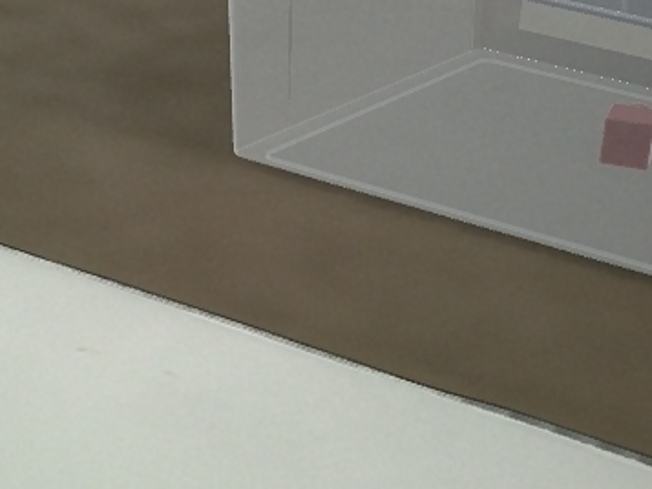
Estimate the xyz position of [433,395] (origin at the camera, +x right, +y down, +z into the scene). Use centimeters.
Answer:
(5.5, 7.7, 113.3)

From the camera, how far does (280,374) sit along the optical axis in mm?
1139

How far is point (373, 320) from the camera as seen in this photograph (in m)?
1.21

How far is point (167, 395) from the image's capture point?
1105 mm

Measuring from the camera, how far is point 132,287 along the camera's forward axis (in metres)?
1.22

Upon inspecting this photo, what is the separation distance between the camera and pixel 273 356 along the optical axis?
45.64 inches

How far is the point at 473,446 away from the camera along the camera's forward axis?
1083mm

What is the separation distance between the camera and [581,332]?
1.22m

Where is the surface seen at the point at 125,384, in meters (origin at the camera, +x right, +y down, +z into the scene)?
(-0.102, 0.071, 1.112)

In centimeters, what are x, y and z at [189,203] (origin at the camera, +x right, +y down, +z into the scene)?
(-8.4, -2.5, 135.1)

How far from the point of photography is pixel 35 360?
1128mm

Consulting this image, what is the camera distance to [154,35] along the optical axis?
1.68 meters
